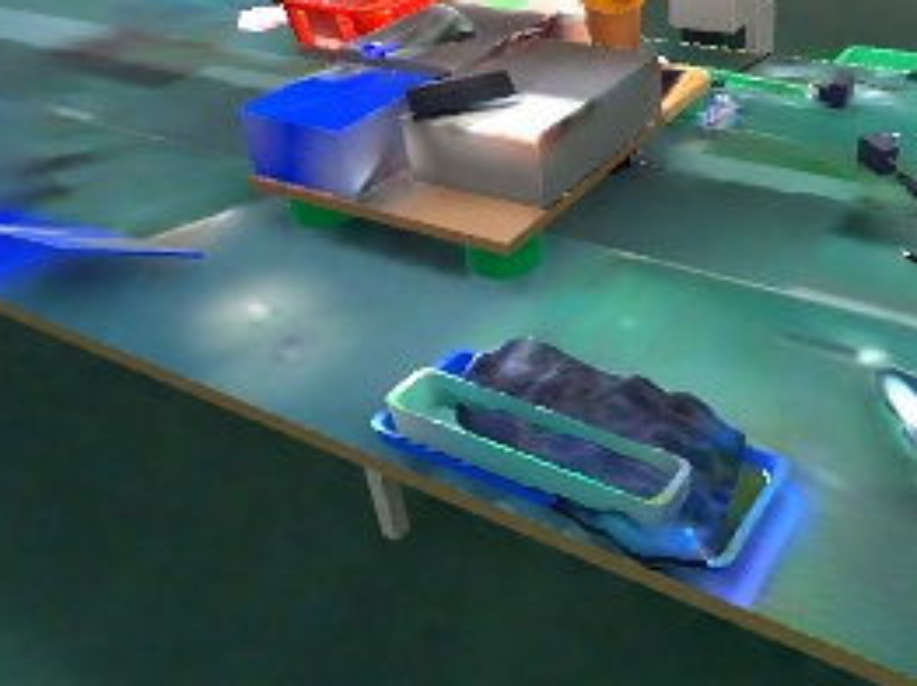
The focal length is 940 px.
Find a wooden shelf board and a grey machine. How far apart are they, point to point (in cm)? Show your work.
Wooden shelf board: at (414, 204), depth ≈ 120.8 cm
Grey machine: at (547, 152), depth ≈ 113.0 cm
Gap across the image ≈ 18.2 cm
Depth gap = 120.8 - 113.0 = 7.8 cm
Straight-line distance = √(gap across the image² + depth gap²) = √(18.2² + 7.8²) = 19.8 cm
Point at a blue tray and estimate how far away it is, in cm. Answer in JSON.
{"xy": [705, 544], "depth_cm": 79.4}
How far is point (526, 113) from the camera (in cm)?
117.3
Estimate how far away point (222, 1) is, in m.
2.310
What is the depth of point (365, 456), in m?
0.953
